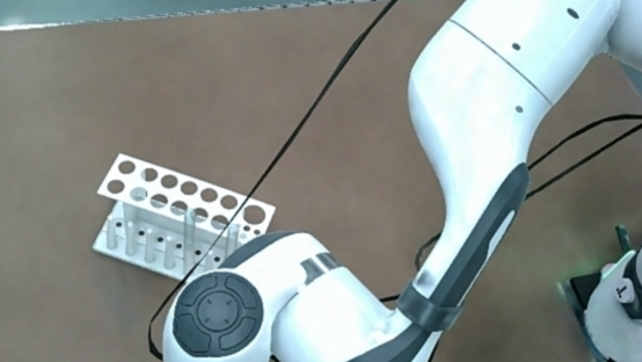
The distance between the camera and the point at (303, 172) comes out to 4.5 ft.
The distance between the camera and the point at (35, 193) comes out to 4.2 ft.
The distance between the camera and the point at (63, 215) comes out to 4.2 ft.
